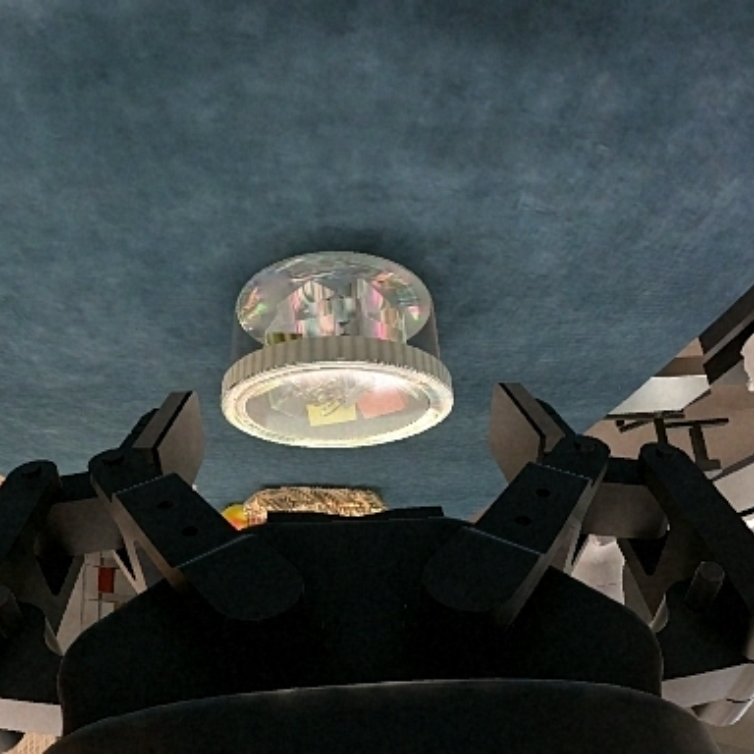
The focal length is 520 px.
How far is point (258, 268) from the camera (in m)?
0.227
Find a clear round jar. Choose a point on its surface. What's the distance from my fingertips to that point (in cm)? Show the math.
Where the fingertips would meet: at (346, 409), depth ≈ 15.4 cm
Clear round jar: at (328, 285), depth ≈ 20.8 cm
Forward = object depth − fingertip depth = 20.8 − 15.4 = 5.4 cm
Right of the fingertips ≈ -0.6 cm
Down from the fingertips ≈ -4.7 cm
Total distance = √(forward² + right² + down²) = √(5.4² + (-0.6)² + (-4.7)²) = 7.2 cm
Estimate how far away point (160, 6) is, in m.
0.112
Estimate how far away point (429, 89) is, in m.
0.143
